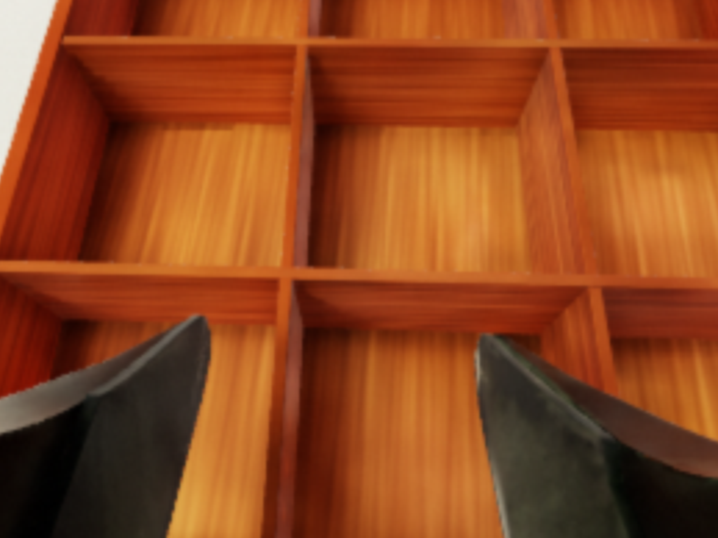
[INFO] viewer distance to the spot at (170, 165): 23 cm
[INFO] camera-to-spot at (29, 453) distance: 8 cm
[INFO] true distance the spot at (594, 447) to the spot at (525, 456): 3 cm
